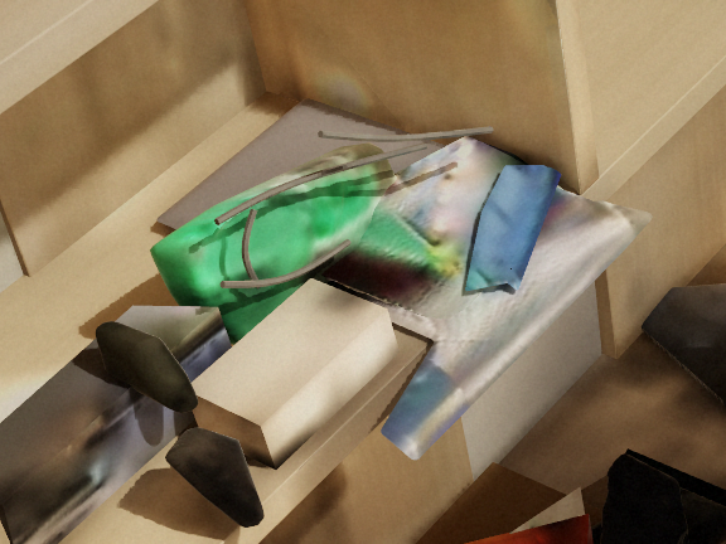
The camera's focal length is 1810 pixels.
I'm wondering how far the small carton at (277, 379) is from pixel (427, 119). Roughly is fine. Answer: About 23 centimeters.
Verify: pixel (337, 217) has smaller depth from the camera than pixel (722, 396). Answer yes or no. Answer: Yes.
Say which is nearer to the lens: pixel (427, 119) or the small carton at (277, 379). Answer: The small carton at (277, 379).
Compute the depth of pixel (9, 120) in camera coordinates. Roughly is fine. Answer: About 95 centimeters.
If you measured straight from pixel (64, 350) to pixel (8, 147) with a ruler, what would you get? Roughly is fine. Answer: About 11 centimeters.
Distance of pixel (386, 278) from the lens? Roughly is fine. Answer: About 93 centimeters.
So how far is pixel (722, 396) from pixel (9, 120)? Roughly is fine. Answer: About 75 centimeters.
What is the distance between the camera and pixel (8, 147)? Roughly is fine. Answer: About 96 centimeters.
